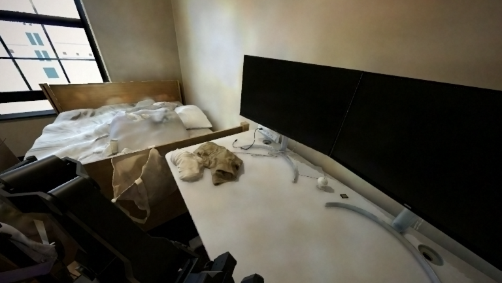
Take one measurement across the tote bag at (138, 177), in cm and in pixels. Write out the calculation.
True span ≈ 38.3 cm
Edges: (115, 156), (162, 200)
Apparent span = √((162 − 115)² + (200 − 156)²) = 64 px
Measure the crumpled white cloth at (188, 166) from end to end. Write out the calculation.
True span ≈ 19.9 cm
Edges: (170, 161), (203, 171)
Apparent span = √((203 − 170)² + (171 − 161)²) = 34 px
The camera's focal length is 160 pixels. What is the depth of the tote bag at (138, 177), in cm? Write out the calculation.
Distance = focal length × true span / apparent span = 160 × 38.3 / 64 = 95.8 cm
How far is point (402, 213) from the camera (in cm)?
61.5
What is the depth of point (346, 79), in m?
0.59
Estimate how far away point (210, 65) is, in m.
1.82
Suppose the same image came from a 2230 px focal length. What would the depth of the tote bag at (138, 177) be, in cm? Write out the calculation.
Distance = focal length × true span / apparent span = 2230 × 38.3 / 64 = 1334.5 cm
